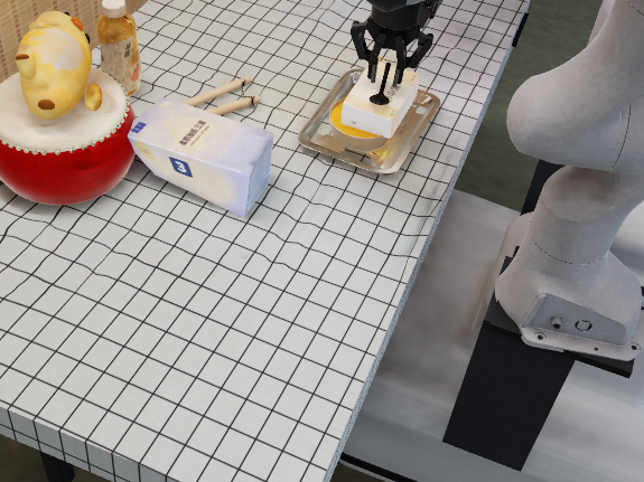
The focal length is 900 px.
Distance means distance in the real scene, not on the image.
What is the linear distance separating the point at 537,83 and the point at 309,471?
55.2 cm

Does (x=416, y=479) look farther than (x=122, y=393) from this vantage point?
Yes

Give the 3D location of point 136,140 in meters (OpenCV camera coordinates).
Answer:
(-0.293, -0.159, 1.401)

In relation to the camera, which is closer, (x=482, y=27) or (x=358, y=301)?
(x=358, y=301)

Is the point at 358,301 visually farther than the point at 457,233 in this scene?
No

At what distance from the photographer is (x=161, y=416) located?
45.92 inches

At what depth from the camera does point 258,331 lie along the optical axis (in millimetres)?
1274

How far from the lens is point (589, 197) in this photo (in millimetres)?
1153

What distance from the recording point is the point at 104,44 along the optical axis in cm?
152.5

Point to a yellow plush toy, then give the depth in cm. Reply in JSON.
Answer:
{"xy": [47, 69], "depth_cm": 130.4}

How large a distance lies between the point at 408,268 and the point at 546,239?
0.792 ft

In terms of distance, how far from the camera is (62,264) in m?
1.33

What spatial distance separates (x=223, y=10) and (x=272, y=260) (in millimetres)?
687

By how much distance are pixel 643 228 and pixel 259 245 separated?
606 mm

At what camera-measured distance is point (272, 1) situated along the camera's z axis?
6.099 ft

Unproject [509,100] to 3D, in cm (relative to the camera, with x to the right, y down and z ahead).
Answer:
(59.3, -44.8, 287.8)

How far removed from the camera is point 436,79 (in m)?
1.71

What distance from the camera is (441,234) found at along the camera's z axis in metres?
1.93

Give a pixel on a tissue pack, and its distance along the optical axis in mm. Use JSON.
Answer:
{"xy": [220, 177], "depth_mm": 1388}
